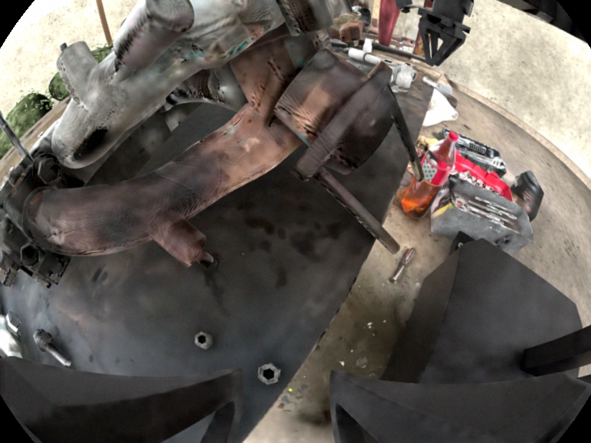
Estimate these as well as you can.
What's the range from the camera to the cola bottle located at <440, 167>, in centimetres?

Close to 59 centimetres.

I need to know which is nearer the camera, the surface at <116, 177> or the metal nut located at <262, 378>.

The closer one is the metal nut located at <262, 378>.

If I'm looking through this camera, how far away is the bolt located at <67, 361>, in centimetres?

Roughly 9 centimetres from the viewpoint.

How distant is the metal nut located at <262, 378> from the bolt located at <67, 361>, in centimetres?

I get 15 centimetres.

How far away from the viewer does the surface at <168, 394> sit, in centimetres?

3 centimetres from the camera.

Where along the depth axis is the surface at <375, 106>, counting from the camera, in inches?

Around 4 inches.

